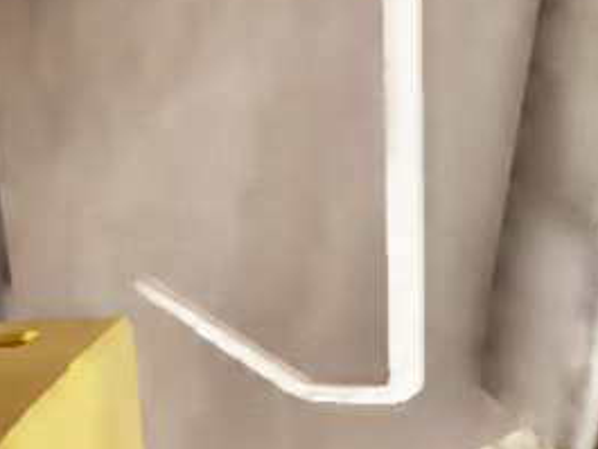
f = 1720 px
[request] If I'm looking through this camera, how far away is the spot at pixel [111, 319] in millimeters?
[reply] 98 millimetres
[request] If I'm looking through this camera, how far away is the spot at pixel [111, 100] in millimeters?
[reply] 168 millimetres
[request] If I'm looking through this camera, how far away is the spot at pixel [3, 10] in millimeters?
[reply] 157 millimetres
[request] If I'm looking through this camera, how far away is the spot at pixel [344, 416] in millimeters?
[reply] 208 millimetres
[request] If I'm looking through this camera, how far away is the spot at pixel [484, 120] in millimeters?
[reply] 201 millimetres
[request] If I'm looking through this camera, how far away is the spot at pixel [429, 280] in millimeters?
[reply] 207 millimetres
